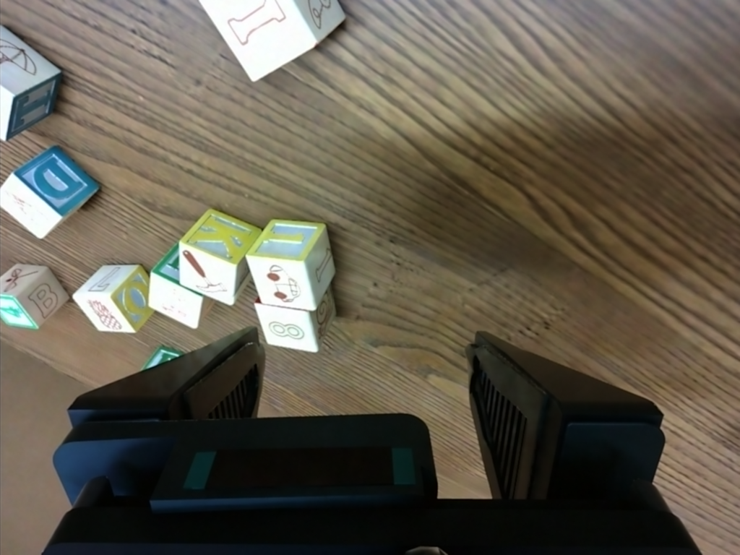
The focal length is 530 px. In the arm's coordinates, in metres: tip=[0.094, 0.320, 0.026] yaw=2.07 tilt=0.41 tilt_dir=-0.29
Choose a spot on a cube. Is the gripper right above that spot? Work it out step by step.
Cube: at (282, 325)
Where the gripper would land: (415, 222)
Error right in the picture ≈ -0.058 m
Error up in the picture ≈ -0.055 m
Picture right, in the arm's axes = (cos(yaw), sin(yaw)) = (cos(2.07), sin(2.07)) = (-0.479, 0.878)
Picture up, in the arm's axes = (-sin(yaw), cos(yaw)) = (-0.878, -0.479)
Move = error right * picture right + error up * picture up = -0.058 * (-0.479, 0.878) + (-0.055) * (-0.878, -0.479) = (0.076, -0.025) m
Goal = tip + move = (0.094, 0.320) + (0.076, -0.025) = (0.170, 0.295) m
Distance to move = sqrt(0.076^2 + (-0.025)^2) = 0.080 m
Lined up (within 0.02 m)? 0.080 >= 0.02, so no
